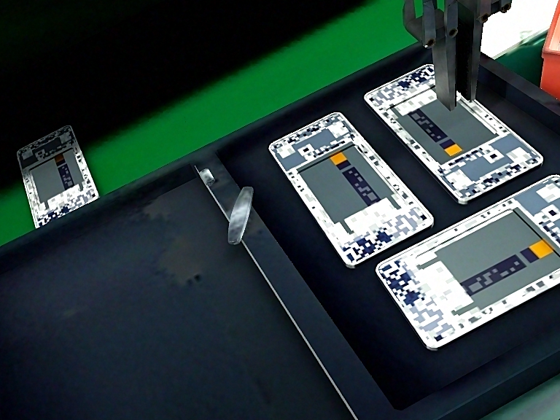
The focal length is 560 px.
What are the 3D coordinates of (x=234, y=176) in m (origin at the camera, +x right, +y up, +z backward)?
(-0.043, 0.031, -0.530)

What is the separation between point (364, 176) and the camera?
0.488 m

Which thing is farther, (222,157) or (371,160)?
(222,157)

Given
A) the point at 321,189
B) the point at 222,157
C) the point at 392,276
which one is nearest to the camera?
the point at 392,276

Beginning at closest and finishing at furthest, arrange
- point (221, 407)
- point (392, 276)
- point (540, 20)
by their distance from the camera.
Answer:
point (221, 407), point (392, 276), point (540, 20)

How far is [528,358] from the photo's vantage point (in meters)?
0.342

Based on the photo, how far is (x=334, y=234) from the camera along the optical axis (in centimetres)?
45.3

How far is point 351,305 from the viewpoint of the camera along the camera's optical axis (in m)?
0.416

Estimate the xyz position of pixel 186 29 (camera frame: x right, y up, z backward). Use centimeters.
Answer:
(-13.5, 25.9, -80.2)

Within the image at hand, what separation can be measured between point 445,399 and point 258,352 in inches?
5.38

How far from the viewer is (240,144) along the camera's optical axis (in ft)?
1.761

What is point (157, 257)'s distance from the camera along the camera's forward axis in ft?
1.608

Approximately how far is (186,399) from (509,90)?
37.7 cm

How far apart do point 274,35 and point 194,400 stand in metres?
0.541

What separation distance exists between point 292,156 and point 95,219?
0.639ft

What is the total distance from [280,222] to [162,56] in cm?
43.9

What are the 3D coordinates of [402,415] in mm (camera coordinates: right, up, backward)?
(75, -125, -339)

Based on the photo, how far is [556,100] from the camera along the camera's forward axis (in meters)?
0.468

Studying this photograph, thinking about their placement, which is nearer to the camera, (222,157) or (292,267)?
(292,267)

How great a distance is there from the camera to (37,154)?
2.379ft

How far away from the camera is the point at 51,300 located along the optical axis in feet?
1.600

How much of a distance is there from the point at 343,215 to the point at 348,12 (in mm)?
416

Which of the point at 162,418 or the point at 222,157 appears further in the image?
the point at 222,157
